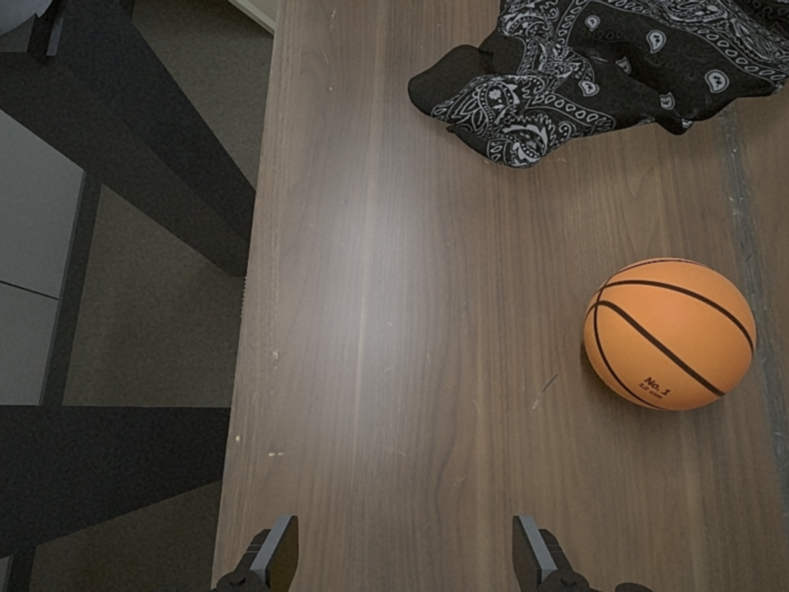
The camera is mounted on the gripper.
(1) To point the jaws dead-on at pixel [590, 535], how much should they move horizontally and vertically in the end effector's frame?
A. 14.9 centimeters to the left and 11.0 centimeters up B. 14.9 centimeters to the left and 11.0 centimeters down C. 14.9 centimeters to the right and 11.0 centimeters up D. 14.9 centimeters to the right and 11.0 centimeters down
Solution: D. 14.9 centimeters to the right and 11.0 centimeters down
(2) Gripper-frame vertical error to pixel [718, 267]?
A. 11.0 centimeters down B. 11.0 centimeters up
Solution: B. 11.0 centimeters up
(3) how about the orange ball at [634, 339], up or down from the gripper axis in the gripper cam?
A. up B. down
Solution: A. up
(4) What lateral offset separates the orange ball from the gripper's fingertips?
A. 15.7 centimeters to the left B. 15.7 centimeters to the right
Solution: B. 15.7 centimeters to the right
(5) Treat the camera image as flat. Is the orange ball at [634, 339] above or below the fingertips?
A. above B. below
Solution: A. above
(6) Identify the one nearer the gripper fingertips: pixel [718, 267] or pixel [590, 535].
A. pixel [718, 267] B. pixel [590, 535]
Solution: B. pixel [590, 535]
